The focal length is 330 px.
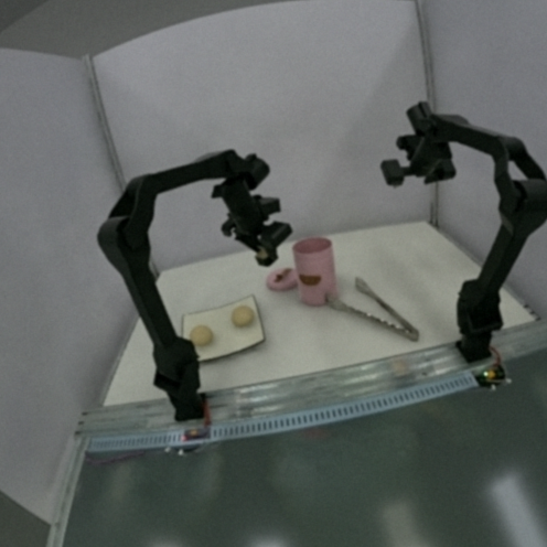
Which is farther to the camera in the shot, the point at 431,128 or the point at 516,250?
the point at 431,128

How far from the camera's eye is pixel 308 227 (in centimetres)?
129.0

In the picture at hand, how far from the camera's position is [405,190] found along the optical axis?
4.016ft

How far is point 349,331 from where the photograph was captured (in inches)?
29.10

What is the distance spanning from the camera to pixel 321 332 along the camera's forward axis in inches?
29.77

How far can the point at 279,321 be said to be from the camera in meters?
0.829

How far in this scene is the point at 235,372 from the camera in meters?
0.695

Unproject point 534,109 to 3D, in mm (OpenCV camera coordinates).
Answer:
(625, -444, 560)

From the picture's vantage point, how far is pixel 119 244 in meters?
0.426

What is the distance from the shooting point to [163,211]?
1222 mm

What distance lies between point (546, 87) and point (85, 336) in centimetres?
132.4

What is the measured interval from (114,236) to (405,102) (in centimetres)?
112.5

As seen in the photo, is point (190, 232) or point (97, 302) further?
point (190, 232)

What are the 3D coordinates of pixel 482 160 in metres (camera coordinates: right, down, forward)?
(0.650, -0.389, 0.853)

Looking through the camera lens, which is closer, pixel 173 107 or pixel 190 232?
pixel 173 107

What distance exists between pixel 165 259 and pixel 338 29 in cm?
111.7

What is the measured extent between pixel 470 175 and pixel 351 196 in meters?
0.465
